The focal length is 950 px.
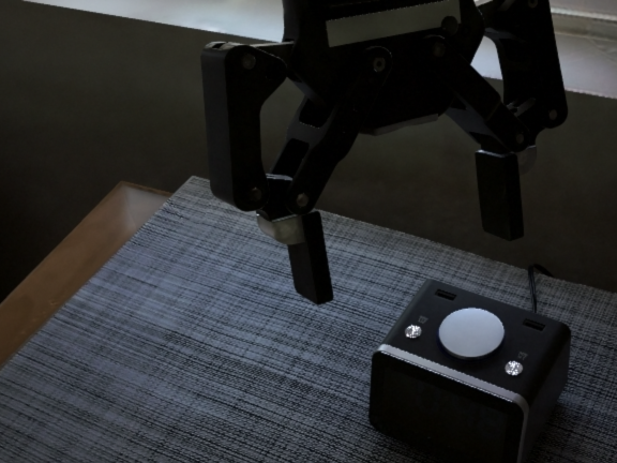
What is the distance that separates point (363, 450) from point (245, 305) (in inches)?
6.21

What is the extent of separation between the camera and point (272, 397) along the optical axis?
0.634 meters

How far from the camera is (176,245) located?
0.761m

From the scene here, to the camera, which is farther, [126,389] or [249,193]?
[126,389]

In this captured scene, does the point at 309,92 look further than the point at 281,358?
No

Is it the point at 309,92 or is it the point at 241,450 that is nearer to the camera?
the point at 309,92

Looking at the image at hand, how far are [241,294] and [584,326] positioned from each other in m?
0.247

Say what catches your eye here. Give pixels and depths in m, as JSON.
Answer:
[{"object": "black alarm clock", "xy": [491, 399], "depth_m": 0.532}]

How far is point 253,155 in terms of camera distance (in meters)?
0.340

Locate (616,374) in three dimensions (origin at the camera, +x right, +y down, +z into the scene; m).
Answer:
(0.199, 0.092, 0.610)

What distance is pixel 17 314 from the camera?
0.727 meters

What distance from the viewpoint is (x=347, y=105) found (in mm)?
347

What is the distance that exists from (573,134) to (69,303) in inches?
15.59

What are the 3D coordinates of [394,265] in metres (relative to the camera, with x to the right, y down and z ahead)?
(0.065, 0.025, 0.711)

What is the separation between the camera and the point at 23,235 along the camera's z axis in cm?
116.3

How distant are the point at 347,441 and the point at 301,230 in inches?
10.81

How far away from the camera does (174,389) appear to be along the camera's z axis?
0.650 m

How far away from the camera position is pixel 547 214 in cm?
74.6
